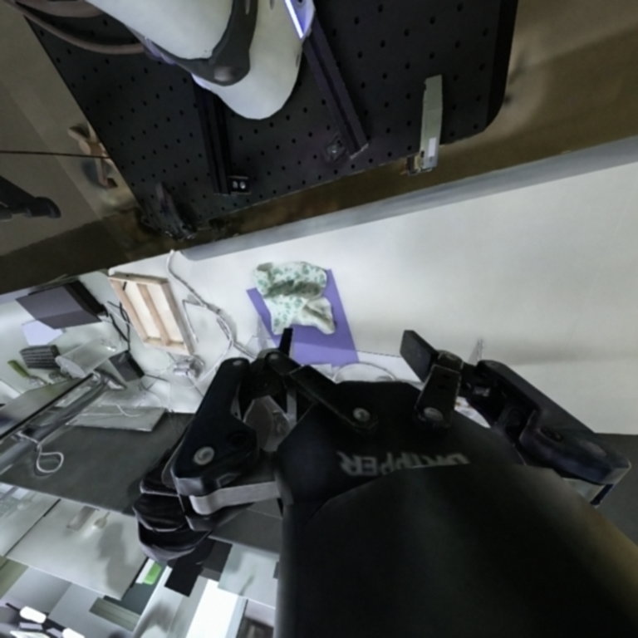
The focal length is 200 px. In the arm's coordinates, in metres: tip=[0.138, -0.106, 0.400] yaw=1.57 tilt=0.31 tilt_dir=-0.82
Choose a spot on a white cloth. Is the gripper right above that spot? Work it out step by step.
White cloth: pixel (301, 282)
Spot straight below the gripper: (359, 240)
Gap right in the image: about -0.133 m
Gap up in the image: about -0.112 m
Image right, in the arm's axes = (cos(yaw), sin(yaw)) = (cos(1.57), sin(1.57)) = (0.001, 1.000)
Image up, in the arm's axes = (-sin(yaw), cos(yaw)) = (-1.000, 0.001)
Move = gap right * image right + gap up * image up = -0.133 * (0.001, 1.000) + (-0.112) * (-1.000, 0.001) = (0.112, -0.133) m
Target = tip + move = (0.138, -0.106) + (0.112, -0.133) = (0.250, -0.239) m
Distance to move = sqrt(0.112^2 + (-0.133)^2) = 0.174 m
Lined up (within 0.02 m)? 0.174 >= 0.02, so no
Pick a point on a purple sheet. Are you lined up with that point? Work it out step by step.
Purple sheet: pixel (341, 337)
Spot straight below the gripper: (359, 240)
Gap right in the image: about -0.013 m
Gap up in the image: about -0.280 m
Image right, in the arm's axes = (cos(yaw), sin(yaw)) = (cos(1.57), sin(1.57)) = (0.001, 1.000)
Image up, in the arm's axes = (-sin(yaw), cos(yaw)) = (-1.000, 0.001)
Move = gap right * image right + gap up * image up = -0.013 * (0.001, 1.000) + (-0.280) * (-1.000, 0.001) = (0.280, -0.013) m
Target = tip + move = (0.138, -0.106) + (0.280, -0.013) = (0.418, -0.119) m
Distance to move = sqrt(0.280^2 + (-0.013)^2) = 0.280 m
Lined up (within 0.02 m)? 0.280 >= 0.02, so no
